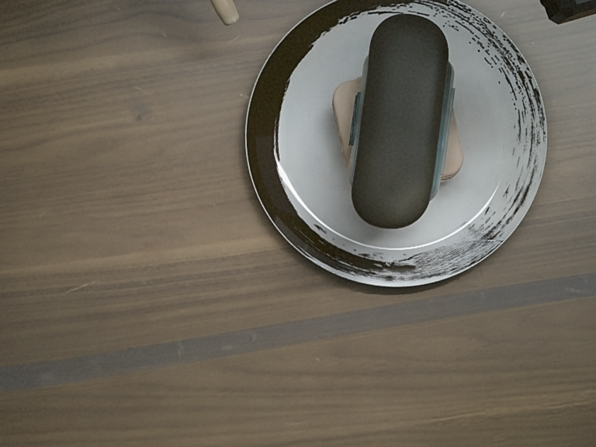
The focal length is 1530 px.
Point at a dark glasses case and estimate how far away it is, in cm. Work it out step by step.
Location: (408, 170)
Edges: (386, 228), (414, 14)
Span in pixels = √((414 − 386)² + (228 − 14)²) = 216 px
True span ≈ 17.0 cm
Distance = focal length × true span / span in pixels = 1530 × 17.0 / 216 = 120.4 cm
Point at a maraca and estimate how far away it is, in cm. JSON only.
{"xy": [222, 5], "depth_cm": 125.4}
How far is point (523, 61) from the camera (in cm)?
131.3
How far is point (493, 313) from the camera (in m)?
1.315
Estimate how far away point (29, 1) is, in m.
1.345
